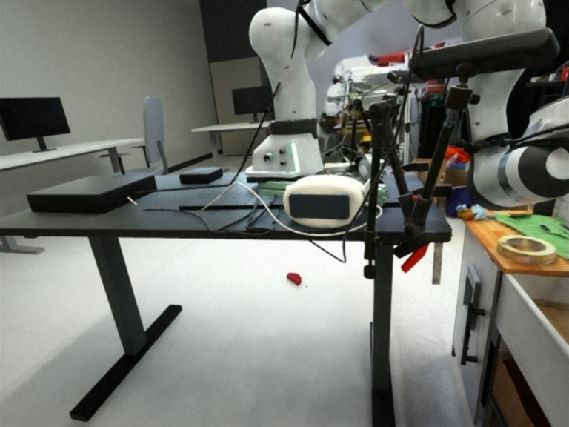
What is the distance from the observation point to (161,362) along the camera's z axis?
1.301 meters

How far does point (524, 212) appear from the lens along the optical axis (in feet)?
3.316

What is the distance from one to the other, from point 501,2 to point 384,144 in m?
0.259

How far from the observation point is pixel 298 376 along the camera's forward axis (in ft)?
3.860

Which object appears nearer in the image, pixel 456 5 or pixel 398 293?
pixel 456 5

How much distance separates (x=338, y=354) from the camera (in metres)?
1.262

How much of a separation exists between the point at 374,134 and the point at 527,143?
0.221 meters

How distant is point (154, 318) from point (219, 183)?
3.079 feet

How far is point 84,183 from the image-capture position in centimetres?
101.7

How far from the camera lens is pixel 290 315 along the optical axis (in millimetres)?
1520

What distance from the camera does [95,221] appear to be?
0.821 m

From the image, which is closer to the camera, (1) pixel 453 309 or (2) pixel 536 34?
(2) pixel 536 34

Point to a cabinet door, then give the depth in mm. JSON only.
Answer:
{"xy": [482, 298], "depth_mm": 840}

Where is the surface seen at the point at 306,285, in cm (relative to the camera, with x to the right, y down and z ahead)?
(12.3, 40.2, 175.8)

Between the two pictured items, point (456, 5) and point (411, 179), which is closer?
point (456, 5)

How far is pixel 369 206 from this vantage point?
0.568 m

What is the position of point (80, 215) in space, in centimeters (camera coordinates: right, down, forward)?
(-57.9, 0.5, 88.7)

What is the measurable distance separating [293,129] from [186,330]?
3.724 ft
